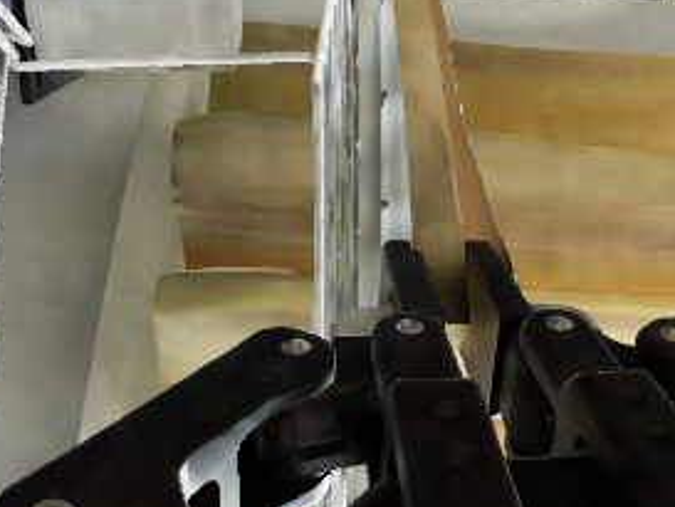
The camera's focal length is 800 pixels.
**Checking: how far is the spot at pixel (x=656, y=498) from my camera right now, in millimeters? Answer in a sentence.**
I'd say 79 mm.

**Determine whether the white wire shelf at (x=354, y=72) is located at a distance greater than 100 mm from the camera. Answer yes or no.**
yes

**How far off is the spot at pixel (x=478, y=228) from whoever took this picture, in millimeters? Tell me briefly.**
Looks like 176 mm.

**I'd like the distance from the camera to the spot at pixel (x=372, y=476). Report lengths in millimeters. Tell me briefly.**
Approximately 124 mm.

